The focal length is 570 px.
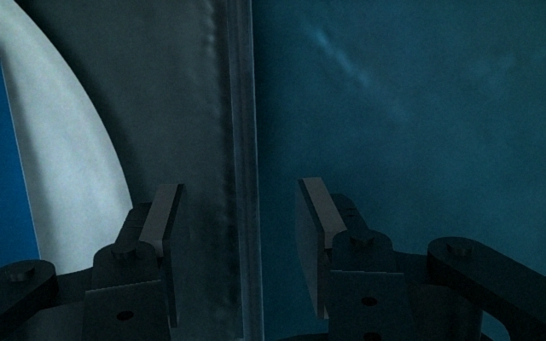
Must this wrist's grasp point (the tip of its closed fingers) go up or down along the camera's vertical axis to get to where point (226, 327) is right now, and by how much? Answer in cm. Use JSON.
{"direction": "down", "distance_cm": 4.0}

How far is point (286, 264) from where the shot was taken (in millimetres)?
193

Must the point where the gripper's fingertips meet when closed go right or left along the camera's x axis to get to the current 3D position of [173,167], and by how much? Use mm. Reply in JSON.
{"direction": "left", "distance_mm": 23}

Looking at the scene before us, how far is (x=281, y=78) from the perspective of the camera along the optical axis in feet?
0.56

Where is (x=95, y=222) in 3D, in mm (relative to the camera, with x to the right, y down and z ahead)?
(-51, 15, 164)

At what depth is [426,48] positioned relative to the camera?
0.17m

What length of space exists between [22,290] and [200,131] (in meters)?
0.08

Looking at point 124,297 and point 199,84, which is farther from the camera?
point 199,84

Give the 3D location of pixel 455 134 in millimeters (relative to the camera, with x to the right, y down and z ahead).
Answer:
(56, -11, 177)

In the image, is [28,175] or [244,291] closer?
[244,291]

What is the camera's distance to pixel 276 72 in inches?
6.75

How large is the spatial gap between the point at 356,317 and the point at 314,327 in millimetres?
124

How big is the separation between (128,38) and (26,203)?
5.4cm

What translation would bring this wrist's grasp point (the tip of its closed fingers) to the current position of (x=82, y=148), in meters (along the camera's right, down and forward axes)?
(-0.044, -0.020, 0.001)

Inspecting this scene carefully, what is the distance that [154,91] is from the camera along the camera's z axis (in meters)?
0.17

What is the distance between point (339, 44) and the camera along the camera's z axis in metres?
0.17

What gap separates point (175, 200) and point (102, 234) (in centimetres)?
3.6

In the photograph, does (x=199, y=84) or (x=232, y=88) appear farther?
(x=199, y=84)

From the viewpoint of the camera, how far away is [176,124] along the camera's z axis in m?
0.17

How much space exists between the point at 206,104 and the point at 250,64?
1.77 inches

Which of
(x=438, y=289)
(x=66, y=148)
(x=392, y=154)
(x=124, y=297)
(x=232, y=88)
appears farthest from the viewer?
(x=392, y=154)

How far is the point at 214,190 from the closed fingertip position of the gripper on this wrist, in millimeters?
29

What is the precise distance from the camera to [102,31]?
0.536 feet

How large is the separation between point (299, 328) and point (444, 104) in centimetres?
9.2

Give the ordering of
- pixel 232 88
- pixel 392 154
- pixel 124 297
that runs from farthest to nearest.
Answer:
1. pixel 392 154
2. pixel 232 88
3. pixel 124 297

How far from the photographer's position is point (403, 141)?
17.8cm

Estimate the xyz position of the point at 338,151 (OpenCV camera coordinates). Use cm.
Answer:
(2.1, -0.6, 17.9)
